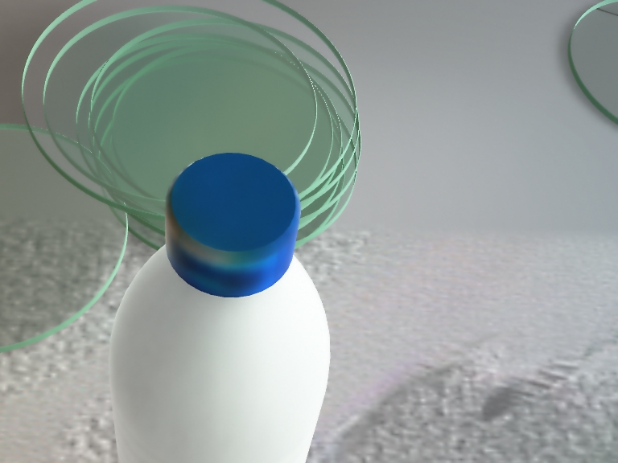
Question: What is the distance between the camera and the point at (333, 458) (inches)? Return JSON.
Answer: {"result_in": 17}

Question: i need the depth for the point at (150, 250)
Measure in inches. Return JSON.
Answer: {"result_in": 19}

Question: Guess how far the point at (552, 220) is from the lens. Measure in inches. Return JSON.
Answer: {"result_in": 20}

